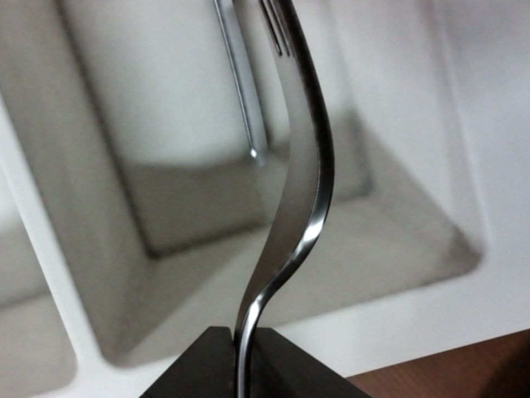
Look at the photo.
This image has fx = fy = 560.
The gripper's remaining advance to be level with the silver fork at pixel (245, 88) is 6 cm.
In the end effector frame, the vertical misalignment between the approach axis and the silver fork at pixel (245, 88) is 5 cm up.
